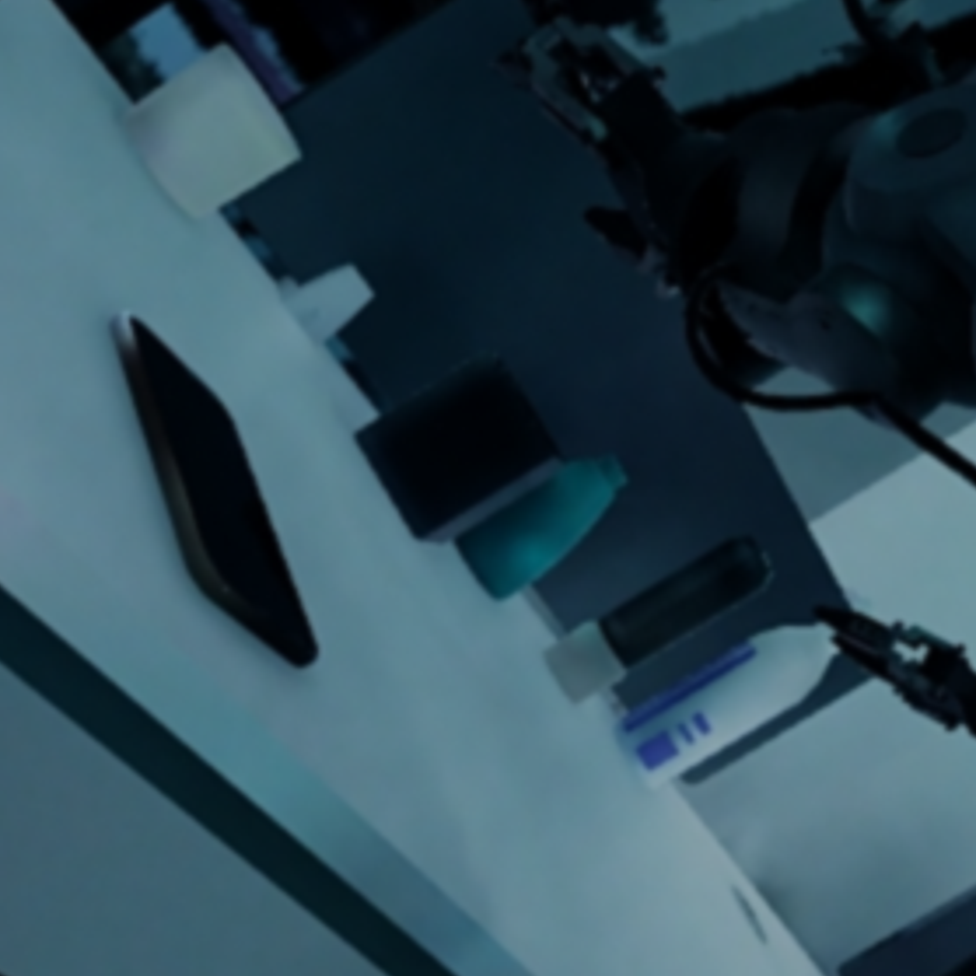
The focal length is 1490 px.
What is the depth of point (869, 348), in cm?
45.4
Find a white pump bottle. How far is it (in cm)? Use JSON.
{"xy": [662, 746], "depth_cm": 132.9}
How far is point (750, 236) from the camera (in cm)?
52.1
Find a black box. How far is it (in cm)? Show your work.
Location: (505, 446)
Edge pixels: (421, 388), (497, 510)
Apparent size = sqrt((497 - 421)^2 + (510 - 388)^2) = 144 px
True size: about 10.4 cm
Distance = focal length * true size / apparent size = 1490 * 10.4 / 144 = 107.6 cm
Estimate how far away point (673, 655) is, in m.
1.399
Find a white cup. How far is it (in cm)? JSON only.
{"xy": [222, 141], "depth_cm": 90.3}
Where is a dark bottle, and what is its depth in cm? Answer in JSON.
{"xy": [582, 655], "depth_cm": 122.2}
